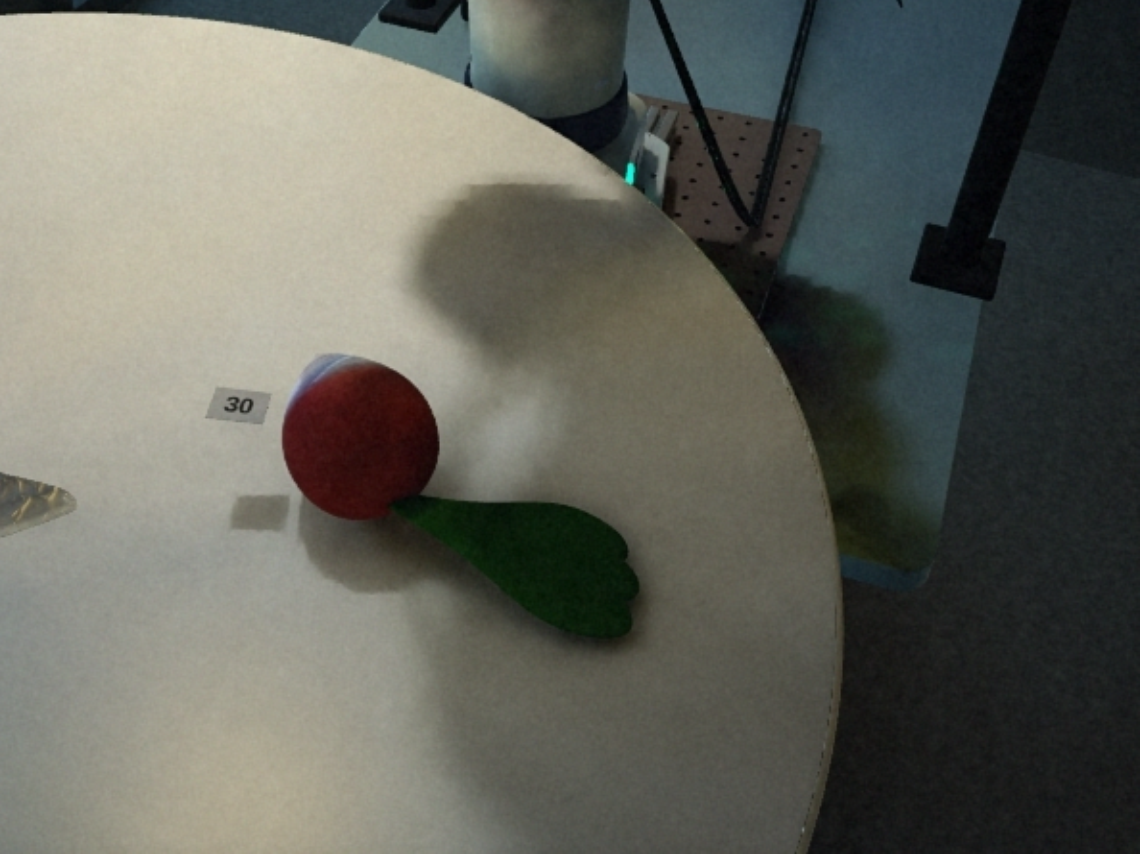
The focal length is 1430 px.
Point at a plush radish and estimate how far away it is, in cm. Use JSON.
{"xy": [350, 461], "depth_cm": 64.4}
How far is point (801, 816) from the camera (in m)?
0.584
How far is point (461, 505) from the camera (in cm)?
67.1
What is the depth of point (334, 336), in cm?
79.4
